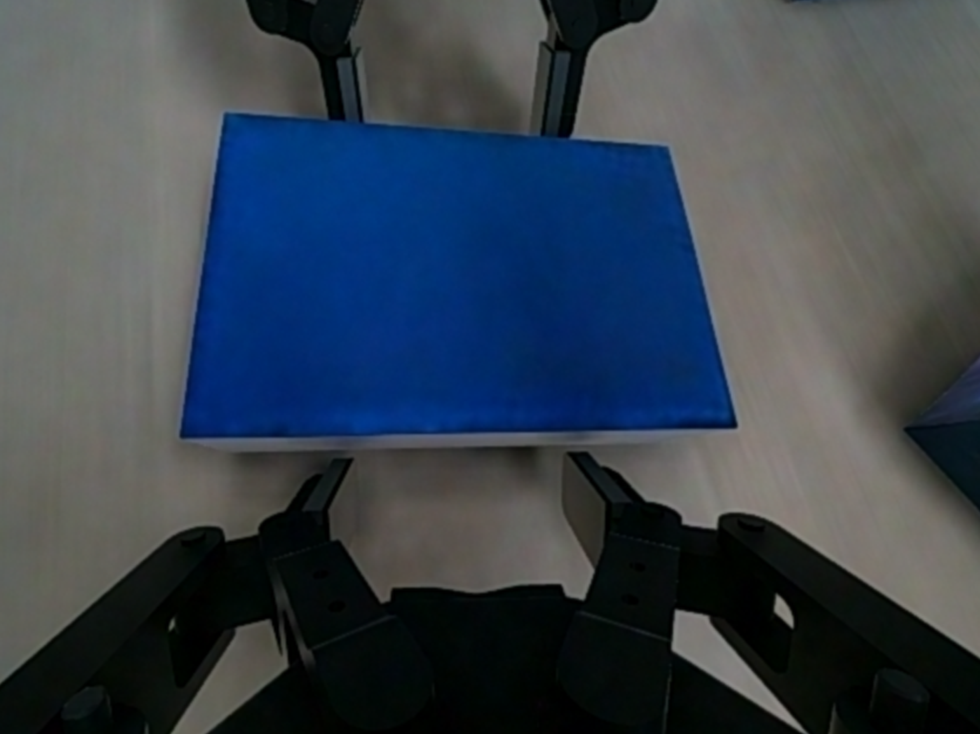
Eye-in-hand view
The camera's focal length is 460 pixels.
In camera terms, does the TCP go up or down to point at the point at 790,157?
up
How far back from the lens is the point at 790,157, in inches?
roughly 9.0 in
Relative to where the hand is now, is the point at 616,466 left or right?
right
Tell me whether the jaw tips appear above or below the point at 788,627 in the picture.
above
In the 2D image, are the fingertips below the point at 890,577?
no
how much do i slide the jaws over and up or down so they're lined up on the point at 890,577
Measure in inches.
right by 6.4 in, then down by 1.7 in
